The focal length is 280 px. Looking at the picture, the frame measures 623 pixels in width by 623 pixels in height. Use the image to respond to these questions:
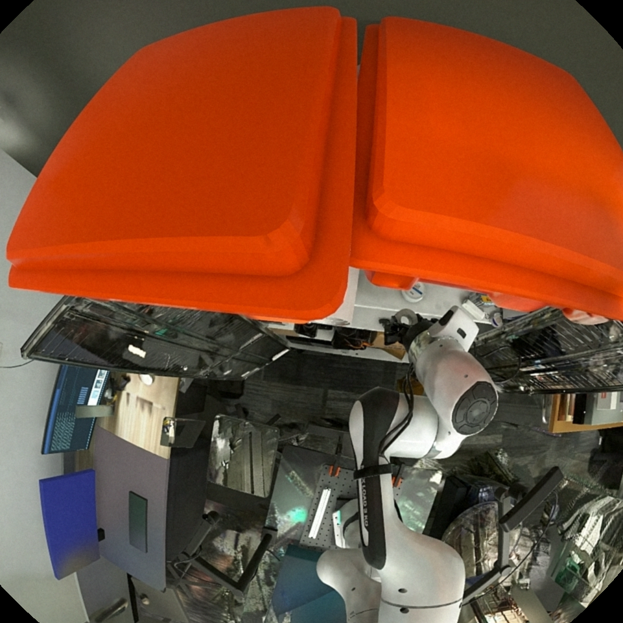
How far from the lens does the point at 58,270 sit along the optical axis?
17.6 cm

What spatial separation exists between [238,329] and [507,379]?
0.935 m

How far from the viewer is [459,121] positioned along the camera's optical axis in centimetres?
17.3

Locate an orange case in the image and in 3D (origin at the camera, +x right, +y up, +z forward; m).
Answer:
(212, 145), at (-0.063, 0.106, 0.152)

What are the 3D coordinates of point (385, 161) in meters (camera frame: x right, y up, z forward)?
(0.050, 0.099, 0.166)

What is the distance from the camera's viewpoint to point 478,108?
0.177 meters

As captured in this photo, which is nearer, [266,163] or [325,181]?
[266,163]

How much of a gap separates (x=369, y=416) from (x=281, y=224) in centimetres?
29.3

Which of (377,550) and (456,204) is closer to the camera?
(456,204)

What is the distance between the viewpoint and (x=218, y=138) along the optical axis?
0.502 feet

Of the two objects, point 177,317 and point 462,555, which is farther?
point 462,555

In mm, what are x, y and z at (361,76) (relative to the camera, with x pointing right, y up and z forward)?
(57, 258, 232)

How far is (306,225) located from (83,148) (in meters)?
0.258

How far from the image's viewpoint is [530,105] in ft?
0.581

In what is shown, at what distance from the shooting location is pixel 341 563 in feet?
1.555

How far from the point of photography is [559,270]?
15.4 cm

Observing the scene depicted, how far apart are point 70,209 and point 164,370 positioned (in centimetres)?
97.1

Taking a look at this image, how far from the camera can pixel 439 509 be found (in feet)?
5.401
